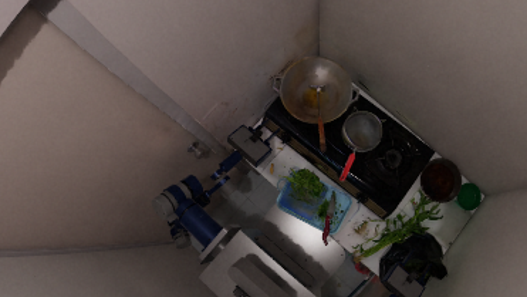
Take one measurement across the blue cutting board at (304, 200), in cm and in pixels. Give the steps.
Real size: about 16.3 cm
Opposite edges: (284, 191), (318, 207)
Size in the image = sqrt((318 - 284)^2 + (207 - 191)^2) = 38 px
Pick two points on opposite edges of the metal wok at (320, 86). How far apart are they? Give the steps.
Real size: about 29.4 cm
Opposite edges: (287, 109), (345, 70)
Size in the image = sqrt((345 - 287)^2 + (109 - 70)^2) = 70 px
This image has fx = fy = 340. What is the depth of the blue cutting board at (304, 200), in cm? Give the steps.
Distance = focal length * real size / size in the image = 340 * 16.3 / 38 = 145.8 cm
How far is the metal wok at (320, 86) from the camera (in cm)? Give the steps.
Distance = focal length * real size / size in the image = 340 * 29.4 / 70 = 142.8 cm
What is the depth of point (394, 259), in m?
1.351
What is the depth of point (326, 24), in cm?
130.8
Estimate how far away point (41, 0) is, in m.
0.412
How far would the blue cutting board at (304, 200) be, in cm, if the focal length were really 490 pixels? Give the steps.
Distance = focal length * real size / size in the image = 490 * 16.3 / 38 = 210.2 cm
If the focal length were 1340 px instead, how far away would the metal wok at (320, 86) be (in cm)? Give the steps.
Distance = focal length * real size / size in the image = 1340 * 29.4 / 70 = 562.8 cm
